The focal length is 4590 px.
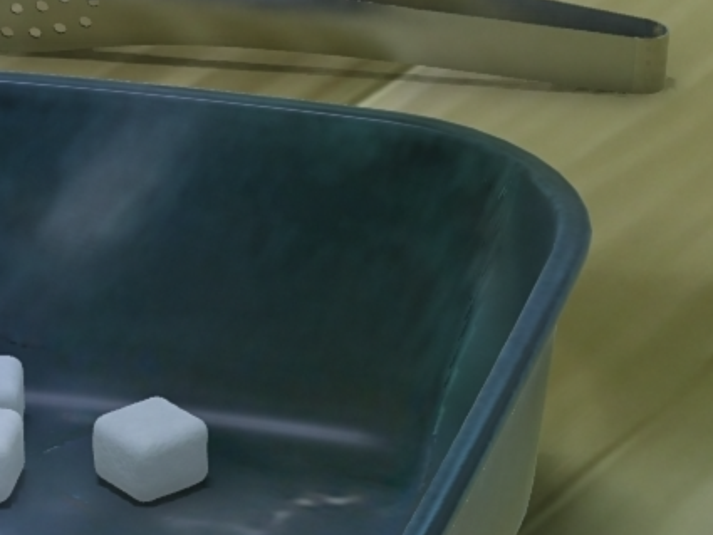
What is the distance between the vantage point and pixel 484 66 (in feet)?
3.297

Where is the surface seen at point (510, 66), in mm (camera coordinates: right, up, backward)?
(34, 44, -1004)

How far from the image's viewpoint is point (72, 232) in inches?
33.49

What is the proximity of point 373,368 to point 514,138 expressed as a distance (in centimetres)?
15.0

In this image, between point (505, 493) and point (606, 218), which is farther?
point (606, 218)

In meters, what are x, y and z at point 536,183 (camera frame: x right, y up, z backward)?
(0.031, 0.015, -0.802)

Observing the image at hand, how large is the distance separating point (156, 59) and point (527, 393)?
10.82 inches

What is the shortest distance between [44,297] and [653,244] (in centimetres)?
14.0

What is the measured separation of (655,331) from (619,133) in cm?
9.8

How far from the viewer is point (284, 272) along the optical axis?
84.1 cm

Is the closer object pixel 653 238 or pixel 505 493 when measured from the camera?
pixel 505 493

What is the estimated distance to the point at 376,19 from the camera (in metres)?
1.005

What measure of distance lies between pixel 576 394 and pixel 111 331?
0.292 feet

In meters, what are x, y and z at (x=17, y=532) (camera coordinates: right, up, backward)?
(-0.060, -0.047, -0.813)

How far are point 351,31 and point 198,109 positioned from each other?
0.174 meters

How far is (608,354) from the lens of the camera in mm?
884

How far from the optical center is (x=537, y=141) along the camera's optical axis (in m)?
0.978

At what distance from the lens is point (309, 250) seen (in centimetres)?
83.8

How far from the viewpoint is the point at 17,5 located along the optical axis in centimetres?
105.3

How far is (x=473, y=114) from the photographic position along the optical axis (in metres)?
0.992
